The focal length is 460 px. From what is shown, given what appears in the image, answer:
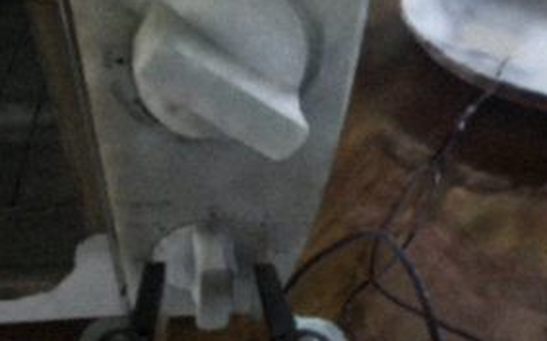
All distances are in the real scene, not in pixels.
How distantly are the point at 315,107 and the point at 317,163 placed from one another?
0.065ft

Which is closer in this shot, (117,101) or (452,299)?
(117,101)

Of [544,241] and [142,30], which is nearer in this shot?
[142,30]

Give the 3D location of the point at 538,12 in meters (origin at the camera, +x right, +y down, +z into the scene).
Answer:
(0.225, -0.136, 0.460)

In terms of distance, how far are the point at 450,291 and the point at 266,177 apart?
0.149 m

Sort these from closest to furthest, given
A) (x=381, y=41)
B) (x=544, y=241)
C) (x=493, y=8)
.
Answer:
(x=544, y=241) → (x=381, y=41) → (x=493, y=8)

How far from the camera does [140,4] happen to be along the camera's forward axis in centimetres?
9.1

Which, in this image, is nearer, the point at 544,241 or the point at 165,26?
the point at 165,26

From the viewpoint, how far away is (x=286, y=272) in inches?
6.67

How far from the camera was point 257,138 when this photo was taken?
9.6 cm

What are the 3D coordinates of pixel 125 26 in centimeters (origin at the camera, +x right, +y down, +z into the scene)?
(-3.1, -3.0, 9.3)

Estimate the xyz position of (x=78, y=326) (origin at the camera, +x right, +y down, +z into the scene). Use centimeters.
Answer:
(-8.9, 7.1, 19.3)

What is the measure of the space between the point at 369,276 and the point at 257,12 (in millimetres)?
166

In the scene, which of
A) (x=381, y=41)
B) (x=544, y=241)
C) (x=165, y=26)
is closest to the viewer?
(x=165, y=26)

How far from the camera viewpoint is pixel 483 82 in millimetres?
331

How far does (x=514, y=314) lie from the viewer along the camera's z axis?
0.765 feet

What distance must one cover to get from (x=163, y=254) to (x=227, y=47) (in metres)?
0.076

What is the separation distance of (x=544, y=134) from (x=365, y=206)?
14.9 centimetres

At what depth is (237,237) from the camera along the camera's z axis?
14.3cm

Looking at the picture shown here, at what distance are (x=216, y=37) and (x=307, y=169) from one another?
0.171 ft

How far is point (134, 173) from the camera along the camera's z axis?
121 mm

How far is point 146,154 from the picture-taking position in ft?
0.384

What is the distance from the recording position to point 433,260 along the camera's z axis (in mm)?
250
